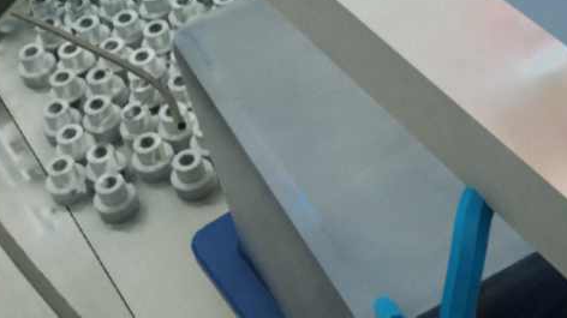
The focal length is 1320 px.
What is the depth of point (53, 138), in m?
0.94
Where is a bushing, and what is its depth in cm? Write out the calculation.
Location: (73, 185)
Endpoints: (58, 156), (74, 204)
Apparent span = √((74 - 58)² + (204 - 156)²) = 51 px
Real span ≈ 3.5 cm
Distance from the camera = focal length × real span / apparent span = 1320 × 3.5 / 51 = 90.6 cm
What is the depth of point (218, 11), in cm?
63.6
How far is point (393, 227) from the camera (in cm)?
51.2
